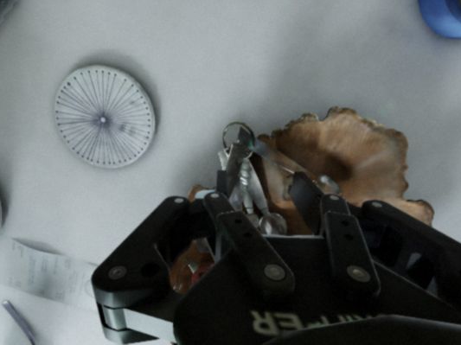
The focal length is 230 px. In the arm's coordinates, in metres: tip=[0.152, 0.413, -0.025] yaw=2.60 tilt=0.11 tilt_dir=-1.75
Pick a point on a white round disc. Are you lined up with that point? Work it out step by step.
White round disc: at (86, 105)
Going straight down, the gripper lands at: (253, 168)
Offset right in the image ≈ -0.167 m
Offset up in the image ≈ 0.049 m
Image right, in the arm's axes = (cos(yaw), sin(yaw)) = (cos(2.60), sin(2.60)) = (-0.857, 0.516)
Image up, in the arm's axes = (-sin(yaw), cos(yaw)) = (-0.516, -0.857)
Move = offset right × image right + offset up × image up = -0.167 × (-0.857, 0.516) + 0.049 × (-0.516, -0.857) = (0.118, -0.128) m
Target = tip + move = (0.152, 0.413) + (0.118, -0.128) = (0.270, 0.285) m
Distance to move = √(0.118² + (-0.128)²) = 0.174 m
Lined up (within 0.02 m)? 0.174 ≥ 0.02, so no
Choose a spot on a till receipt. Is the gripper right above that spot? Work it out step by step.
Till receipt: at (49, 269)
Going straight down, the gripper lands at: (253, 168)
Offset right in the image ≈ -0.250 m
Offset up in the image ≈ -0.159 m
Image right, in the arm's axes = (cos(yaw), sin(yaw)) = (cos(2.60), sin(2.60)) = (-0.857, 0.516)
Image up, in the arm's axes = (-sin(yaw), cos(yaw)) = (-0.516, -0.857)
Move = offset right × image right + offset up × image up = -0.250 × (-0.857, 0.516) + (-0.159) × (-0.516, -0.857) = (0.296, 0.007) m
Target = tip + move = (0.152, 0.413) + (0.296, 0.007) = (0.448, 0.420) m
Distance to move = √(0.296² + 0.007²) = 0.296 m
Lined up (within 0.02 m)? 0.296 ≥ 0.02, so no
